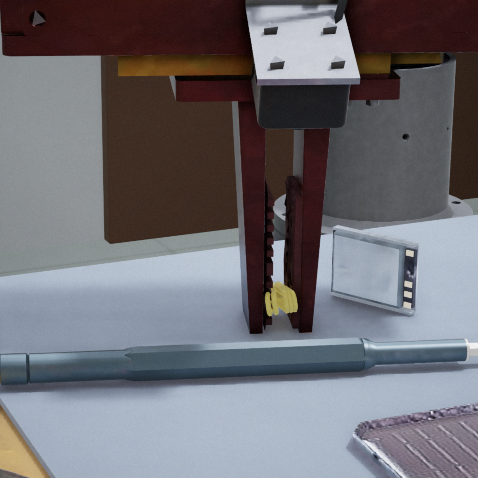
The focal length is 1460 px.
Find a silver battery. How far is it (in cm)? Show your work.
Pixel: (395, 276)
Opposite edges: (366, 304), (381, 234)
Apparent size = √((381 − 366)² + (304 − 234)²) = 72 px
Physical size ≈ 2.4 cm
Distance from the camera = focal length × physical size / apparent size = 1460 × 2.4 / 72 = 48.7 cm
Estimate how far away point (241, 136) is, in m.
0.428
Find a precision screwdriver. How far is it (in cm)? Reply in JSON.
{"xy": [223, 363], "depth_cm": 40.9}
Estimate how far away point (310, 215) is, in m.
0.437
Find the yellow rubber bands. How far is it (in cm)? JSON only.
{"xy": [287, 303], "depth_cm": 43.9}
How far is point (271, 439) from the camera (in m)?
0.376
